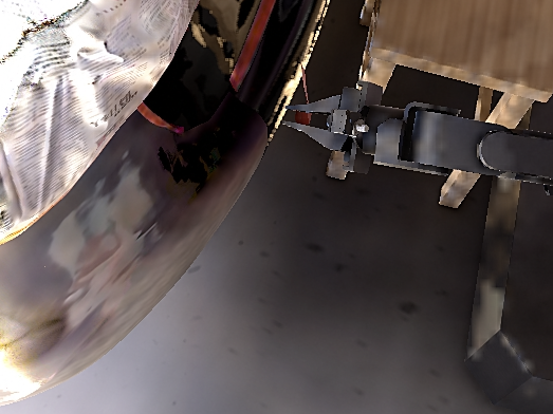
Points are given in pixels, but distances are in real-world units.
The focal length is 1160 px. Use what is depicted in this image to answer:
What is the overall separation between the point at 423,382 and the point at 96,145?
1.076m

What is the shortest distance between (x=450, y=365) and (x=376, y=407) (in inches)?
6.16

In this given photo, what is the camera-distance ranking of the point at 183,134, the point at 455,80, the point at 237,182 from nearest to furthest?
the point at 183,134
the point at 237,182
the point at 455,80

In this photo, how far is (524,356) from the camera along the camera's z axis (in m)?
1.812

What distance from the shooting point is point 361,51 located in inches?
89.68

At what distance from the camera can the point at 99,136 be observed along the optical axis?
1.121 metres

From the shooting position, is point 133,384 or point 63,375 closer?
point 63,375

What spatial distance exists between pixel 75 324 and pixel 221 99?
0.320 meters

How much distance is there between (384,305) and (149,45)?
1.114 meters

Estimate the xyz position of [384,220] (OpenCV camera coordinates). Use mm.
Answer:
(200, 24, 2149)

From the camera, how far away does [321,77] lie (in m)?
2.245

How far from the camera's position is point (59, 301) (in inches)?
50.30

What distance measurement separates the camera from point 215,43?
138.0cm

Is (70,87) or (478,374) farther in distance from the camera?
(478,374)

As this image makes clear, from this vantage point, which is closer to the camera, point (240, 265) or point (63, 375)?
point (63, 375)

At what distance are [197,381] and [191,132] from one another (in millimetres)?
725

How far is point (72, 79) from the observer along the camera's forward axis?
1.028 metres

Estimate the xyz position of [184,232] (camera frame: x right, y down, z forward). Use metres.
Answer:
(-0.112, 0.031, 1.417)

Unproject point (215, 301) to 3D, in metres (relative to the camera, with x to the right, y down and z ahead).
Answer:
(-0.107, 0.166, 2.050)

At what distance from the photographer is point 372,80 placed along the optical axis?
5.952 ft

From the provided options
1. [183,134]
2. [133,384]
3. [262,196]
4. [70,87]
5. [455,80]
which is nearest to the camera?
[70,87]

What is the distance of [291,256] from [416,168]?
84.9 centimetres

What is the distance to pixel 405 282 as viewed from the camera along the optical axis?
2.108 metres
